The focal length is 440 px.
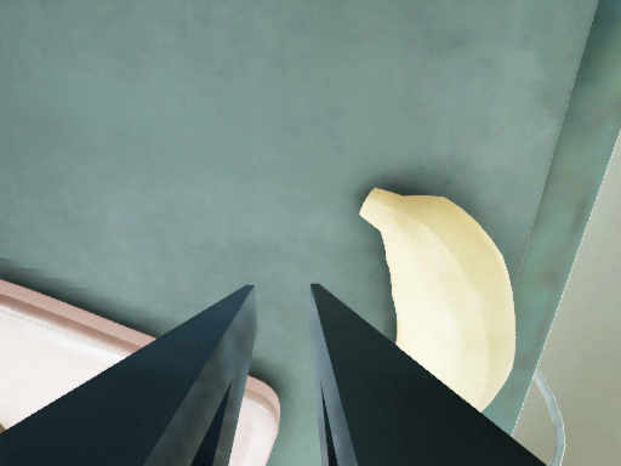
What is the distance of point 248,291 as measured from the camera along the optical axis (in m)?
0.076

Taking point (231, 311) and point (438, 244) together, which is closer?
point (231, 311)

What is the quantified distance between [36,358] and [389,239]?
13.9 cm

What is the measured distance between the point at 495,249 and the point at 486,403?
5.3 centimetres

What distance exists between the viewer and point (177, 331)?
62 mm

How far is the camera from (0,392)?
0.573 ft

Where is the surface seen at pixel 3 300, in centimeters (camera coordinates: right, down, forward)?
(-10.6, 2.3, 15.3)

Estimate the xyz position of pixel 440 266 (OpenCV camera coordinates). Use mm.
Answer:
(37, 9, 126)

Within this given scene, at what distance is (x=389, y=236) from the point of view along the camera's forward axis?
136 millimetres

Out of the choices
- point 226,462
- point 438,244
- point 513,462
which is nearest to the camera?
point 513,462

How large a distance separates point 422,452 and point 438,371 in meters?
0.103

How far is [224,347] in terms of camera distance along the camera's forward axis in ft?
0.206

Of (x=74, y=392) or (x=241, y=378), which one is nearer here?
(x=74, y=392)

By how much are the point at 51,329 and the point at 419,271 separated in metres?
0.127

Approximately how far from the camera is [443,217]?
127mm

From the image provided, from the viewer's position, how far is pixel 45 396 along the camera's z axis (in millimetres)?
175

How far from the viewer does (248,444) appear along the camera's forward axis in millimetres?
180
